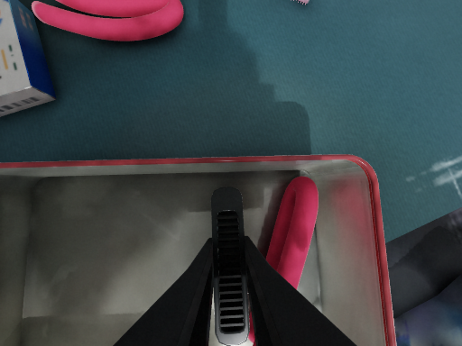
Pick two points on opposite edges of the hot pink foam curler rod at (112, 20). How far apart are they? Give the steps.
Real size ≈ 12.8 cm
Edges: (39, 20), (182, 20)
Size in the image = 182 - 39 = 143 px
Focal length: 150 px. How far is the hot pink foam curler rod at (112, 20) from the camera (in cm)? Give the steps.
Distance = focal length * real size / size in the image = 150 * 12.8 / 143 = 13.4 cm
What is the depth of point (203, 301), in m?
0.076
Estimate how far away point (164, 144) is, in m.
0.135
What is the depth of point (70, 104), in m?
0.136
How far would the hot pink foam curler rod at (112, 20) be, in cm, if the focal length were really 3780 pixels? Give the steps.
Distance = focal length * real size / size in the image = 3780 * 12.8 / 143 = 338.3 cm
